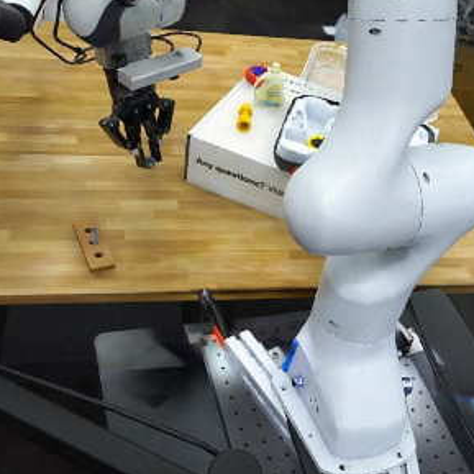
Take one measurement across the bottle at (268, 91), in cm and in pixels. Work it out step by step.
True size ≈ 7.8 cm
Endpoints: (268, 70), (268, 108)
Size in the image = 108 - 70 = 38 px
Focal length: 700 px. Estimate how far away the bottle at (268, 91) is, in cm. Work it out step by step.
Depth = focal length * true size / size in the image = 700 * 7.8 / 38 = 143.7 cm
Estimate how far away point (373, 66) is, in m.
0.690
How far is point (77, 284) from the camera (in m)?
1.124
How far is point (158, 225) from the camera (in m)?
1.259
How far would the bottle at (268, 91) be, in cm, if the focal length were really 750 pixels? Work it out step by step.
Depth = focal length * true size / size in the image = 750 * 7.8 / 38 = 153.9 cm
